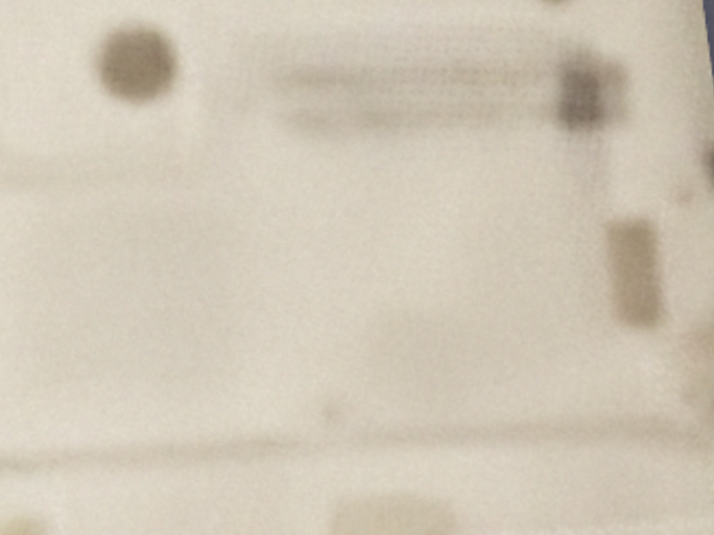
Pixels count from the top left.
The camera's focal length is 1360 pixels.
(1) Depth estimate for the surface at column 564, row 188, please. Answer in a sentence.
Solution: Its depth is about 10.2 centimeters.
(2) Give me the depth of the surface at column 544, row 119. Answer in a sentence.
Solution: It's 10.3 centimeters away.
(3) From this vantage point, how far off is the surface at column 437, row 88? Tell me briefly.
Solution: Around 10.3 centimeters.
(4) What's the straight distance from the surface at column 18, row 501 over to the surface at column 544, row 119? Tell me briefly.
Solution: Roughly 4.8 centimeters.
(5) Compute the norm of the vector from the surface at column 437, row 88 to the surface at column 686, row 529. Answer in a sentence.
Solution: The distance is about 3.7 centimeters.
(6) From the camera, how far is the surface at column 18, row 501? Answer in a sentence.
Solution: It's 9.5 centimeters away.
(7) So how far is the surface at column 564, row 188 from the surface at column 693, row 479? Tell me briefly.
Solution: approx 2.3 centimeters
